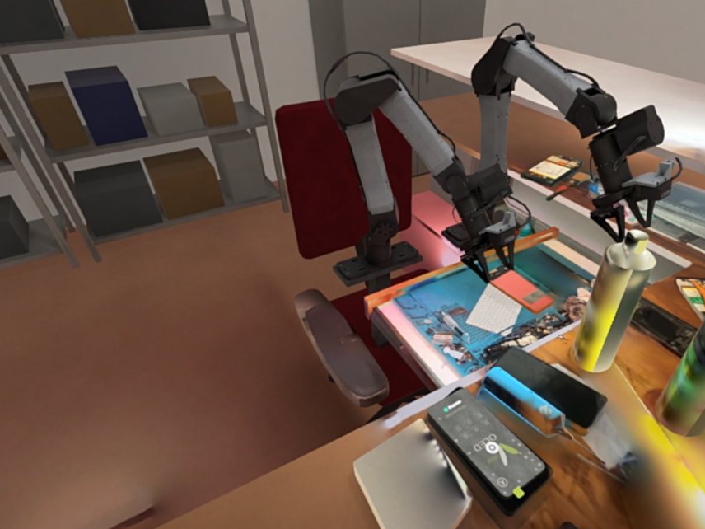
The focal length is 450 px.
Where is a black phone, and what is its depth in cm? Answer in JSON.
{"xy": [539, 483], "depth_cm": 57.3}
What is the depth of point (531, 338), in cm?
91.7
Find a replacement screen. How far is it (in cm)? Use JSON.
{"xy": [512, 470], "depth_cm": 57.6}
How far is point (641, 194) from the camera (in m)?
0.84
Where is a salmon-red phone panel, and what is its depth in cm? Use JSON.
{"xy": [515, 291], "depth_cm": 98.4}
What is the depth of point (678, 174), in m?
0.86
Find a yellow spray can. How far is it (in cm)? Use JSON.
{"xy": [629, 277], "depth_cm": 60.2}
